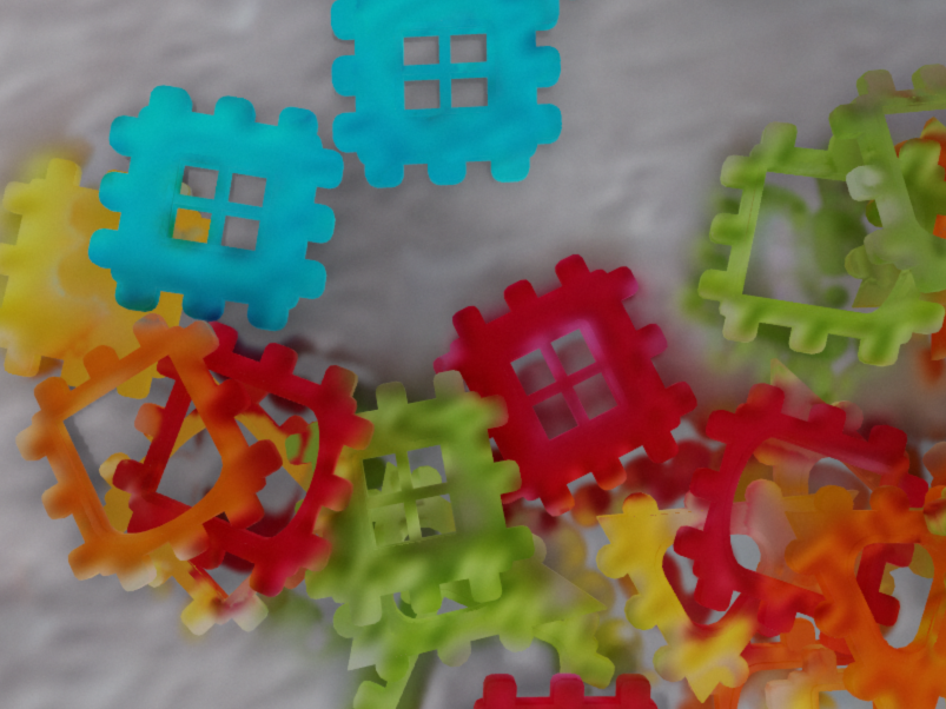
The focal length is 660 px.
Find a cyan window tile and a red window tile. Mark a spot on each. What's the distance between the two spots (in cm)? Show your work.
Cyan window tile: at (275, 292), depth ≈ 15.8 cm
Red window tile: at (601, 310), depth ≈ 16.0 cm
Offset across the image ≈ 7.9 cm
Depth offset = 16.0 - 15.8 = 0.2 cm
Total distance = sqrt(offset across the image^2 + depth offset^2) = sqrt(7.9^2 + 0.2^2) = 7.9 cm
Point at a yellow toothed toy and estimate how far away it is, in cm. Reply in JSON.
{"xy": [712, 654], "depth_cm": 15.3}
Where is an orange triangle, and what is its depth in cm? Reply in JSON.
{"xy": [829, 549], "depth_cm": 14.7}
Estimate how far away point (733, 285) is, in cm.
15.9
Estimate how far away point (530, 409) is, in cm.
15.9
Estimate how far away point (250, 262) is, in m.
0.158
